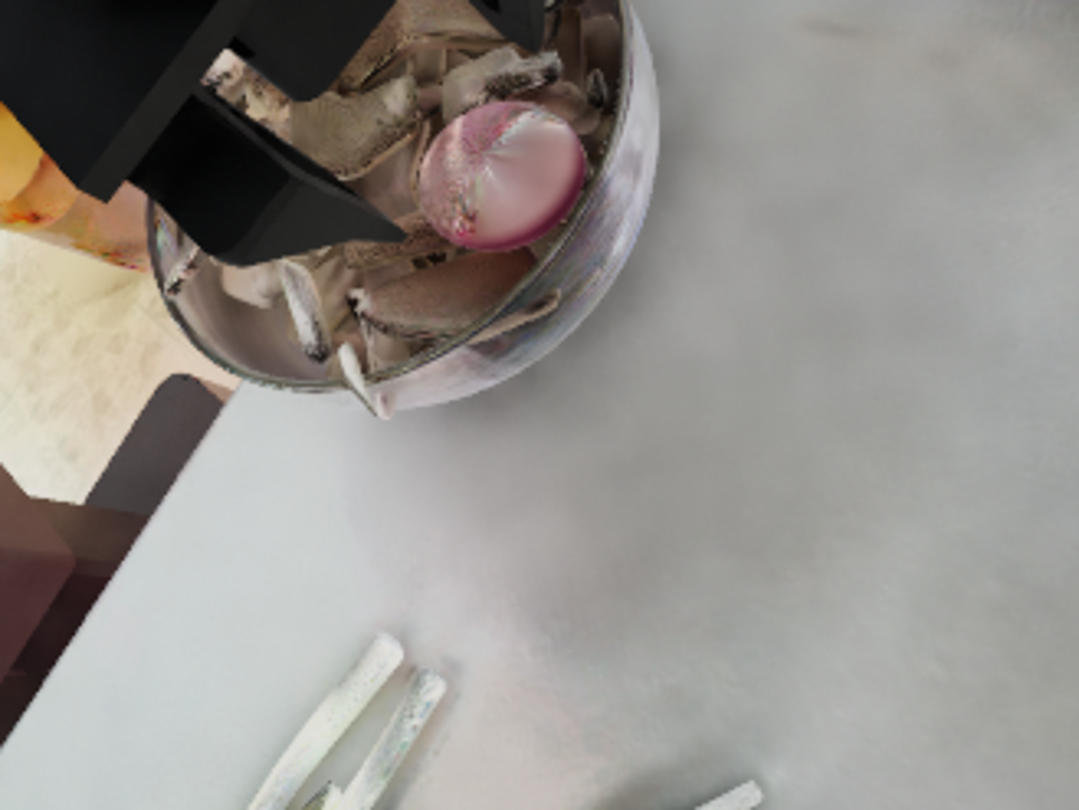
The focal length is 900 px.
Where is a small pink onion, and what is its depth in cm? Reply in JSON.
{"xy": [516, 185], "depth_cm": 23.2}
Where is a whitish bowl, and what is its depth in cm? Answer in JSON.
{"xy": [611, 241], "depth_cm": 25.2}
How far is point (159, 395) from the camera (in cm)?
117.4
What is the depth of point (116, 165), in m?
0.132
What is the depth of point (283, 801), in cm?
29.9
